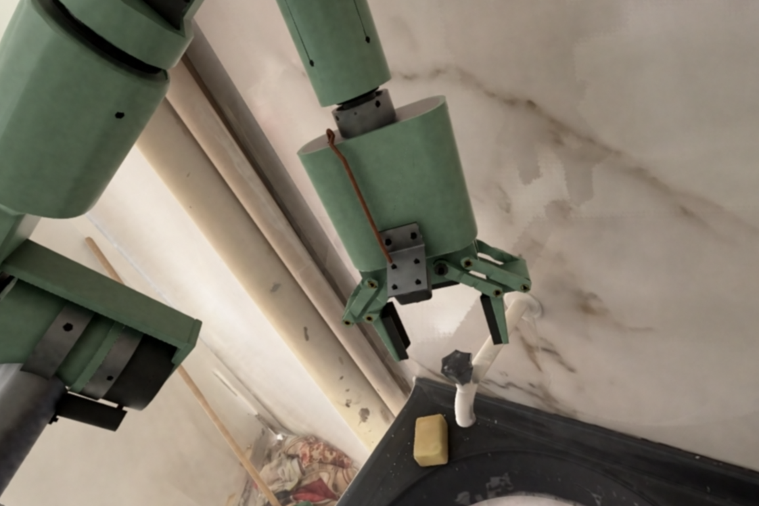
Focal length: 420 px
is the yellow soap bar thinner than 2.8 centimetres across Nope
How long do you think the yellow soap bar is? Give it in centimeters. 7.4
Depth reading at the yellow soap bar? Give it in centimeters. 63.8
